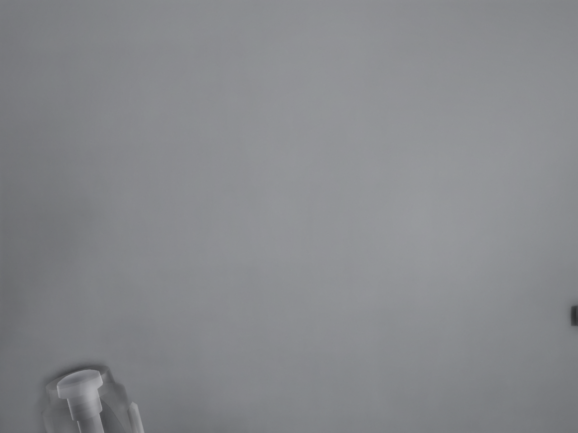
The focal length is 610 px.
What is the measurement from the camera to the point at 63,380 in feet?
0.40

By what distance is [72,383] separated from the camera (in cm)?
12.0

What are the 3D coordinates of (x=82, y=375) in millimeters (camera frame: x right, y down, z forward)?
(-41, 32, 123)

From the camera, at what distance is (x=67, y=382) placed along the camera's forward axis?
0.12 m

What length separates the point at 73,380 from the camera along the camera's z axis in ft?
0.40

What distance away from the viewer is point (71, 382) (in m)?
0.12

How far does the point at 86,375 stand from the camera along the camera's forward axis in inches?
4.81

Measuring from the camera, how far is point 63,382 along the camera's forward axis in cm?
12.2

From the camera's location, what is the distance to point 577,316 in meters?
0.14

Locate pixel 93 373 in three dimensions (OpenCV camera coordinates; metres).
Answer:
(-0.039, 0.032, 0.124)

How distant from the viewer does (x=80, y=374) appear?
0.408 feet

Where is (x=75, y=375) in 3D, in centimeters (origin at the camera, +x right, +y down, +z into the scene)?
(-4.3, 3.2, 12.4)
